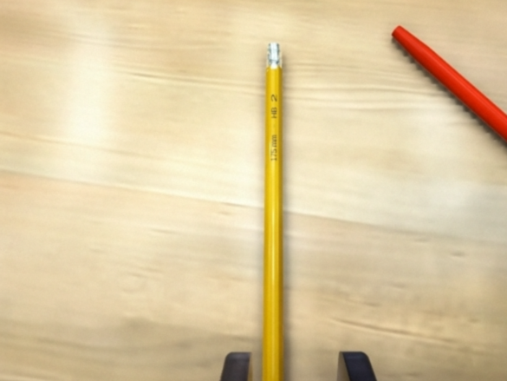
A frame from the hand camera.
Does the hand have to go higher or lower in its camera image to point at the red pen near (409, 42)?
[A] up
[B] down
[A] up
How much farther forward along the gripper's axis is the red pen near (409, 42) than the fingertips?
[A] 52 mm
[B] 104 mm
[B] 104 mm
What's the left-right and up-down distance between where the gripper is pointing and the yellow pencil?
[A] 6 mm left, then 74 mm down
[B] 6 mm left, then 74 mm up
[B] 6 mm left, then 74 mm up
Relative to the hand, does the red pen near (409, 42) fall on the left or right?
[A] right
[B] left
[A] right
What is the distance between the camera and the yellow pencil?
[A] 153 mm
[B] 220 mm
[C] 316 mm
[A] 153 mm
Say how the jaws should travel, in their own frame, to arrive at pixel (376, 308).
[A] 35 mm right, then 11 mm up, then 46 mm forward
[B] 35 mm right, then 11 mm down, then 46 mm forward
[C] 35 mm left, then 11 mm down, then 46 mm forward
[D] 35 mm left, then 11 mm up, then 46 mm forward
[B] 35 mm right, then 11 mm down, then 46 mm forward
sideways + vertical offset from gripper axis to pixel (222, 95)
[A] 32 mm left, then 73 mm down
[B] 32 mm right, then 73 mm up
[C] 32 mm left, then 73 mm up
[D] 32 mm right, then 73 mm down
[C] 32 mm left, then 73 mm up
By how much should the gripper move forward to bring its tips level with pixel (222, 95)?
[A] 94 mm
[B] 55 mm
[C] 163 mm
[A] 94 mm
